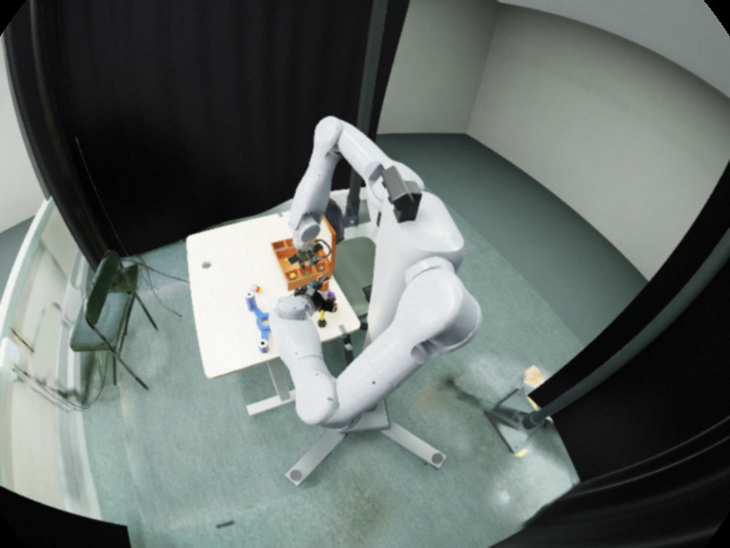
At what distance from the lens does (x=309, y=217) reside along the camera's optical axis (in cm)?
95.1

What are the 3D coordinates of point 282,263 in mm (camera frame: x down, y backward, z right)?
(-48, -1286, -361)

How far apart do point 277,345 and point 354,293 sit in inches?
29.47

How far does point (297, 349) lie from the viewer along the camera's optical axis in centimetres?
64.1

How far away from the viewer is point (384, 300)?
2.217 feet

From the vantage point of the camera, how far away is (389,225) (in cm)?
60.9

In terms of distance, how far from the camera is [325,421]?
49.8cm

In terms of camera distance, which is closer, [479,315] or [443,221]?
[479,315]

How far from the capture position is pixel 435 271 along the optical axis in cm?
48.3

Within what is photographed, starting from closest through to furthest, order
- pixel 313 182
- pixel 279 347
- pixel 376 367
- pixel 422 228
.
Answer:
pixel 376 367 < pixel 422 228 < pixel 279 347 < pixel 313 182

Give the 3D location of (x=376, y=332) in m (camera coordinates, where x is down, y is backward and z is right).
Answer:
(0.157, -0.795, 0.032)

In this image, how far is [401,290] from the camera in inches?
23.51

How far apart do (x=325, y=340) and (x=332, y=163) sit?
1.990 feet

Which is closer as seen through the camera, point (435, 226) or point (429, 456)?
point (435, 226)

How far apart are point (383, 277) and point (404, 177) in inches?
9.78

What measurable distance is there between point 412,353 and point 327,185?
628mm

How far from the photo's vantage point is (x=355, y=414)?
0.503 metres
